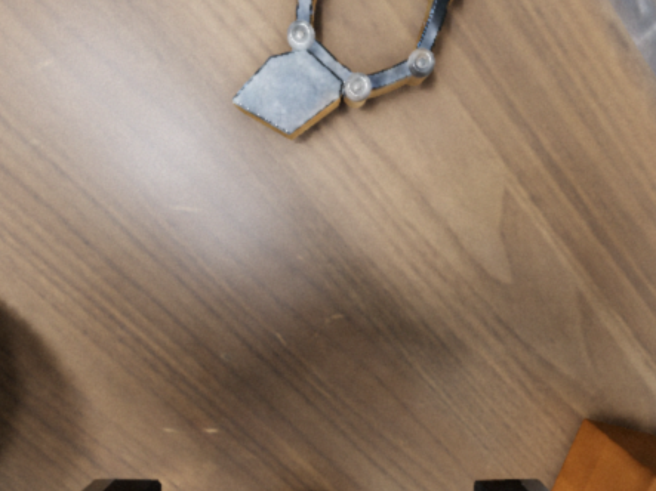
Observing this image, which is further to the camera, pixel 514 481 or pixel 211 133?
pixel 211 133

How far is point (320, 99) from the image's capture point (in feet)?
0.437

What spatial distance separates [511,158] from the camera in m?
0.149

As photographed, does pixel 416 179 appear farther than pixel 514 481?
Yes

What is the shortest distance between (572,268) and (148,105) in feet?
0.601

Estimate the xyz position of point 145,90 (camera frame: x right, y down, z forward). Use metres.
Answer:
(-0.067, -0.056, 0.142)

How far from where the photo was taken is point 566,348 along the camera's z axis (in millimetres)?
159

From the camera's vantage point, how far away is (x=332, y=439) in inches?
6.34

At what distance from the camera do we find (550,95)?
14.6cm

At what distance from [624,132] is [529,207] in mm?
47

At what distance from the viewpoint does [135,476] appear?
0.161 metres

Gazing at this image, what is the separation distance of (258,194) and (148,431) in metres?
0.115

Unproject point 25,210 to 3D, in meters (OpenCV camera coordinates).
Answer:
(-0.115, -0.012, 0.146)

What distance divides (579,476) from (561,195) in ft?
0.414

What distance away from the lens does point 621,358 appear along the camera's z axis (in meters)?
0.160

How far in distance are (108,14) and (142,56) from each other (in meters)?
0.017

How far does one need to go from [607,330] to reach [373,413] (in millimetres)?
112

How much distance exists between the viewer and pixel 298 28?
130 millimetres

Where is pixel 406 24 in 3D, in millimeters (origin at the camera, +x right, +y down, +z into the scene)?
(30, -81, 142)

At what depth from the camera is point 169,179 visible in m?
0.146

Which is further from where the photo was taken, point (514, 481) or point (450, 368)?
point (450, 368)
